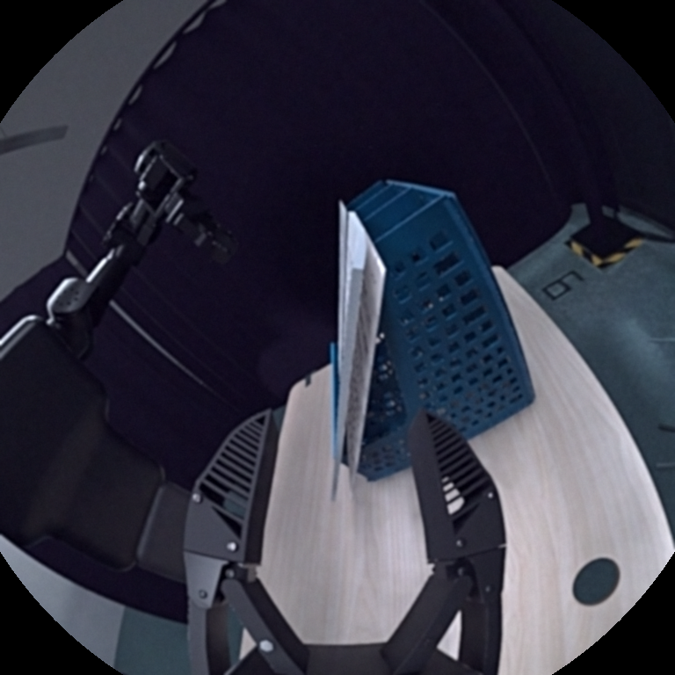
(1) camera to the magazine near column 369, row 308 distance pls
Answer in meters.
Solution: Depth: 0.164 m.
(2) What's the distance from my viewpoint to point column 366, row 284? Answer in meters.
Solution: Somewhere near 0.176 m.
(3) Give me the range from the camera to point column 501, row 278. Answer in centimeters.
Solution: Estimated at 45.9 cm.
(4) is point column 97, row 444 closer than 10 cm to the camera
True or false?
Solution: False
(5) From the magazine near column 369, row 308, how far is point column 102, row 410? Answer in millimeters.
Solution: About 458 mm apart.
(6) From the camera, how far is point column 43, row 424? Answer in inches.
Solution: Point column 43, row 424 sits about 8.4 in away.
